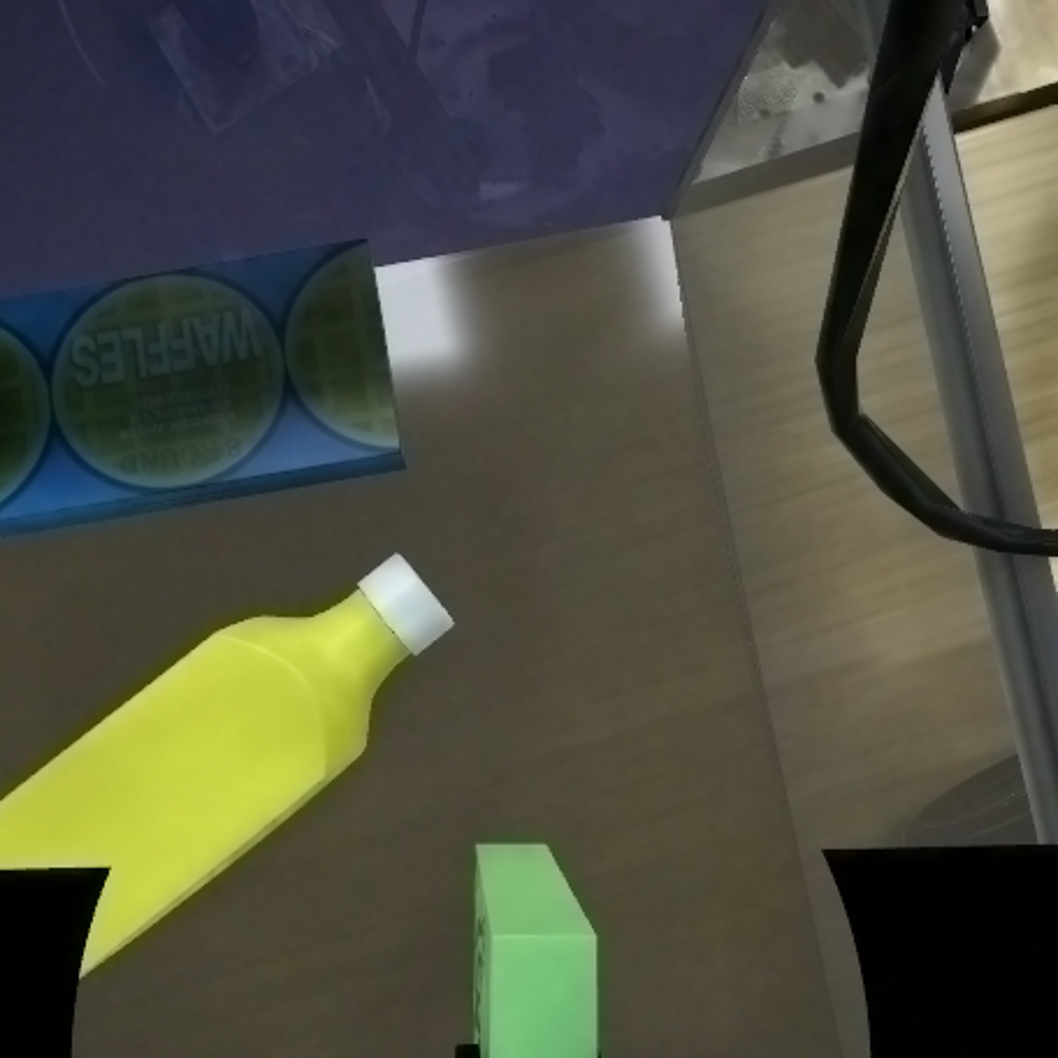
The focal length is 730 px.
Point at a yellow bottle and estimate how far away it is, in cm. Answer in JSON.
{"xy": [274, 683], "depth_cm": 18.7}
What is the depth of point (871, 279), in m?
0.078
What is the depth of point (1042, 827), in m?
0.120
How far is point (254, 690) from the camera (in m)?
0.187
